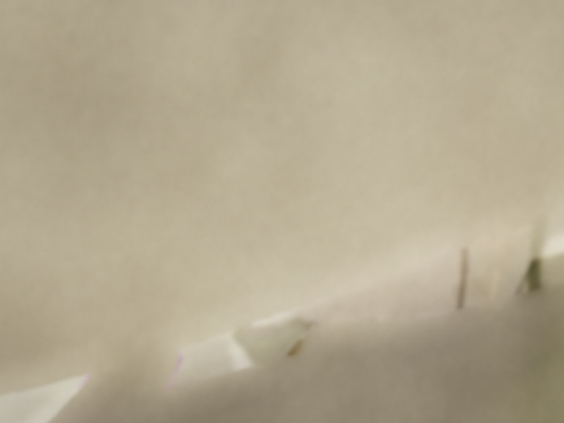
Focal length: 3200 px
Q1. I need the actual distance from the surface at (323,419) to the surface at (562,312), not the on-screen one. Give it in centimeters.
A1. The Euclidean distance from the surface at (323,419) to the surface at (562,312) measures 40 centimetres.

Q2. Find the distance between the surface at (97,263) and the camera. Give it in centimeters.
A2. The distance from the camera to the surface at (97,263) comes out to 402 centimetres.

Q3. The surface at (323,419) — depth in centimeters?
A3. The distance from the camera to the surface at (323,419) is 425 centimetres.

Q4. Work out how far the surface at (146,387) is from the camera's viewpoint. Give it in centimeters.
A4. The surface at (146,387) lies at roughly 410 centimetres from the camera.

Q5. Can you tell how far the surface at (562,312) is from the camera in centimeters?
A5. Looking through the camera, the surface at (562,312) is about 442 centimetres away.

